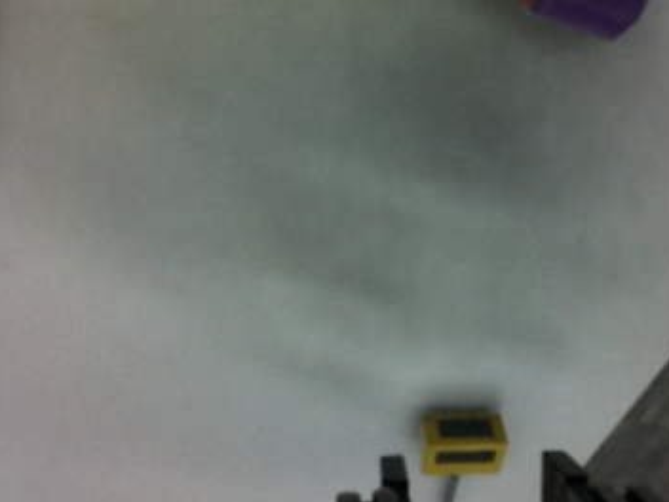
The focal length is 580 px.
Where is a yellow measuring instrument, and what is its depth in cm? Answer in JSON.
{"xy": [470, 445], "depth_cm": 20.9}
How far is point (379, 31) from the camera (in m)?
0.143
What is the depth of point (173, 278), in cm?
18.3
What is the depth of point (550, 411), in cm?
22.4
